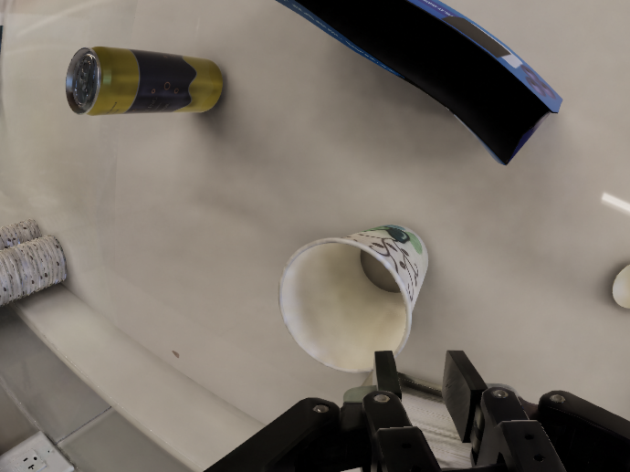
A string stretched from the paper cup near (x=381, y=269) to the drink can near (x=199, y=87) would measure 23 cm.
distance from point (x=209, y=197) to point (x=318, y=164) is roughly 13 cm
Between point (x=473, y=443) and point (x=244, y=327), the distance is 35 cm.
